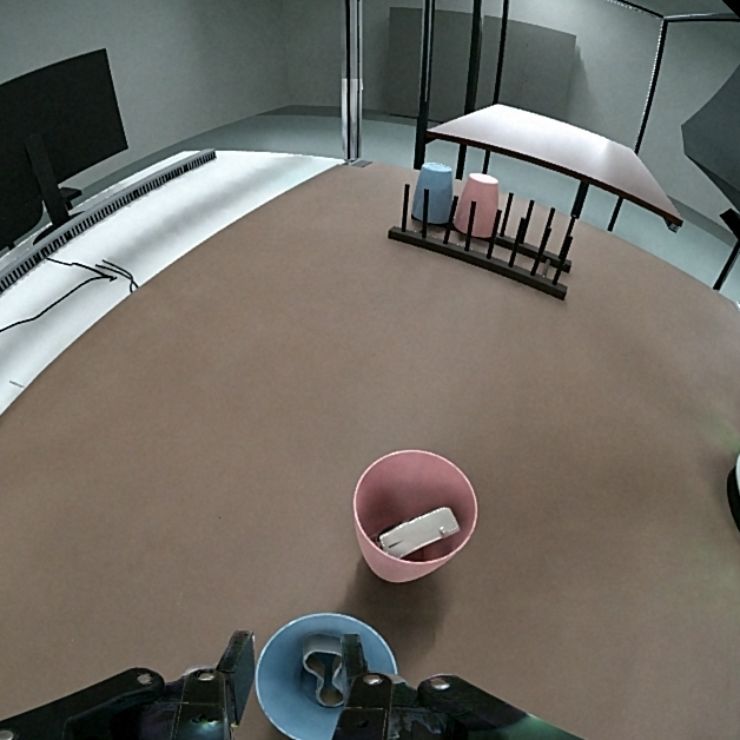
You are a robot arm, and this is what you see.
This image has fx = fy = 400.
the small box seen at (424, 523) depth along approach from the gripper tips	4.3 inches
the spot at (324, 427) depth along approach from the gripper tips	10.2 inches
the white figure eight band seen at (334, 643) depth along approach from the gripper tips	4.0 inches
the spot at (425, 596) depth along approach from the gripper tips	6.6 inches
the spot at (88, 586) depth along approach from the gripper tips	7.1 inches
Vertical direction from the gripper's centerline to the small box seen at (424, 523) in wrist view	Up
the white figure eight band seen at (334, 643) offset left or right of the jaws	0.7 inches to the right
